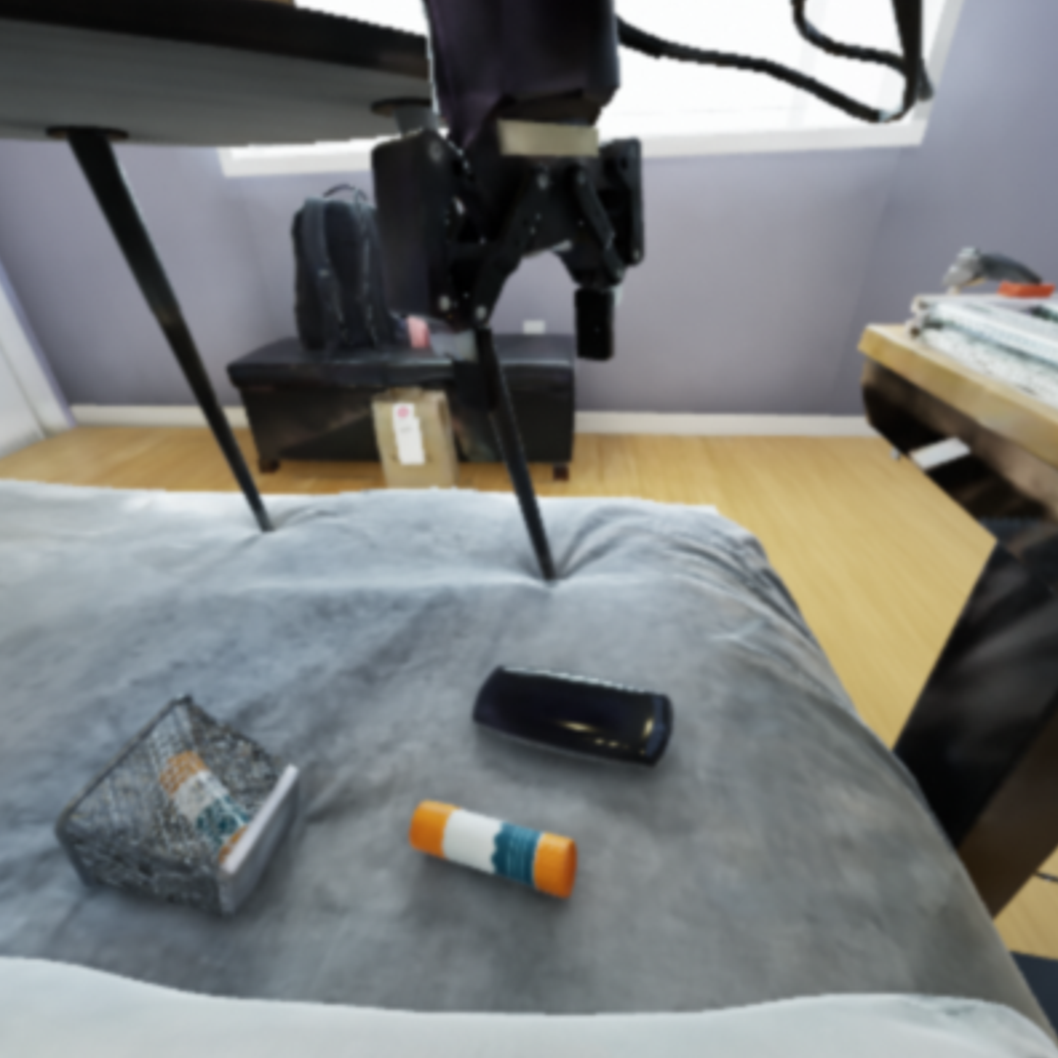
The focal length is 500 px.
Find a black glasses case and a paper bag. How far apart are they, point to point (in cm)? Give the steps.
Black glasses case: at (621, 728), depth ≈ 35.7 cm
Paper bag: at (420, 418), depth ≈ 156.6 cm
Offset across the image ≈ 50.9 cm
Depth offset = 156.6 - 35.7 = 120.9 cm
Straight-line distance = sqrt(offset across the image^2 + depth offset^2) = sqrt(50.9^2 + 120.9^2) = 131.2 cm
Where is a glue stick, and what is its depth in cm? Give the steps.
Location: (546, 858)
Edge pixels: (445, 828), (573, 871)
Size in the image = sqrt((573 - 445)^2 + (871 - 828)^2) = 135 px
True size ≈ 8.1 cm
Distance = focal length * true size / size in the image = 500 * 8.1 / 135 = 30.0 cm
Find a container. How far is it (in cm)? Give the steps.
Location: (268, 840)
Edge pixels: (104, 768), (261, 875)
Size in the image = sqrt((261 - 104)^2 + (875 - 768)^2) = 190 px
True size ≈ 12.5 cm
Distance = focal length * true size / size in the image = 500 * 12.5 / 190 = 32.9 cm
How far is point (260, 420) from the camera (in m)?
1.86
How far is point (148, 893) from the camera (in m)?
0.33
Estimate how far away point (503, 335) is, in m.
2.01
